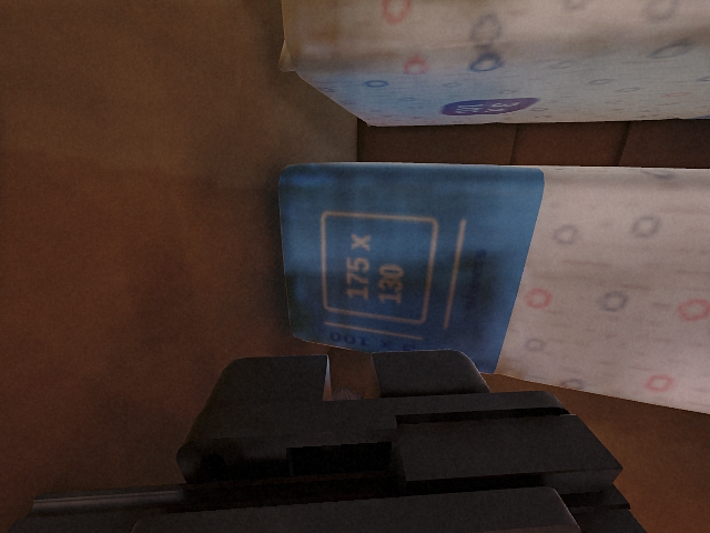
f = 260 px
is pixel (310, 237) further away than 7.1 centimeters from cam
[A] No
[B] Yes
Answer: B
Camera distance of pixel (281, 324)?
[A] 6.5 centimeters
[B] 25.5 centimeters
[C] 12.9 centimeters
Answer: C
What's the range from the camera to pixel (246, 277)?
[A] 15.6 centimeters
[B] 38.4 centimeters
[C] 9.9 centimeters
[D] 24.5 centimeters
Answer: C
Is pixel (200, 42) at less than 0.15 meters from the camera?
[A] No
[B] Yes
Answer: B
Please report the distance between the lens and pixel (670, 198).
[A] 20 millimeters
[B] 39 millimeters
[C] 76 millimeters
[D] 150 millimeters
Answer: C
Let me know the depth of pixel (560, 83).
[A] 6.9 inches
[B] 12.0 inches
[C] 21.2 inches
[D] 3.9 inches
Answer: D
